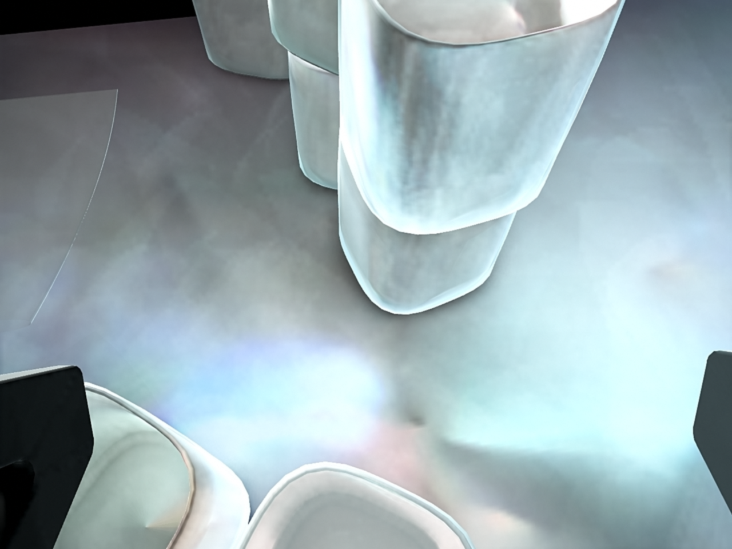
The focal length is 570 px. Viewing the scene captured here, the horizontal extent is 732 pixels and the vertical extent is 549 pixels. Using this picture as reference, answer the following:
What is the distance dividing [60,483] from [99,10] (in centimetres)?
158.6

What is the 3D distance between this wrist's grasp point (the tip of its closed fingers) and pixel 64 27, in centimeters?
164.7

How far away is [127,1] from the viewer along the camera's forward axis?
1.38 meters

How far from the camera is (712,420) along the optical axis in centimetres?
7.9

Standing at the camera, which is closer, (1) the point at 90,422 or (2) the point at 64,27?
(1) the point at 90,422

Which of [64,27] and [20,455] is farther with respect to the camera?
[64,27]

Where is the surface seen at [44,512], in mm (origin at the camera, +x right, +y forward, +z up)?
(-41, 73, -30)

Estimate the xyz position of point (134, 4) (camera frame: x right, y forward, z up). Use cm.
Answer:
(-55.9, 138.6, 65.0)

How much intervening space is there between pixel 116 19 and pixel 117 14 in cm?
1.6

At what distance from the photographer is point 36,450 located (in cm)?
7.1

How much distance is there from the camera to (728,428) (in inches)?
2.99

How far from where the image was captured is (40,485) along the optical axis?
72 millimetres

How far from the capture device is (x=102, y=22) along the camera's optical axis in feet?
4.64

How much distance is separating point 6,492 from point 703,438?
93 mm

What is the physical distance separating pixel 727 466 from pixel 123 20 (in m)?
1.63

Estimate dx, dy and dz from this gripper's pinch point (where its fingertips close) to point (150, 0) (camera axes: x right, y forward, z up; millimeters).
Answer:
(-522, 1298, 678)

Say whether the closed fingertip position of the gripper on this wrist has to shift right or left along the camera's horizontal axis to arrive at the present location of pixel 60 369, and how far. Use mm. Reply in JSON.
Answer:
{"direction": "left", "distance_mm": 44}

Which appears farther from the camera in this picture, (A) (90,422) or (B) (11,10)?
(B) (11,10)

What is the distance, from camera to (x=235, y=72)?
1.221ft

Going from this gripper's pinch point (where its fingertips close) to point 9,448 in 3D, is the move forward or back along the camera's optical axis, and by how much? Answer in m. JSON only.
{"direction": "back", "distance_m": 0.018}

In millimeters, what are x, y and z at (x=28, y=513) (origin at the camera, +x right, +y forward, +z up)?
(-41, 70, -29)

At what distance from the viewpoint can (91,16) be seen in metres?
1.40

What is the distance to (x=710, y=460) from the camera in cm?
8.0
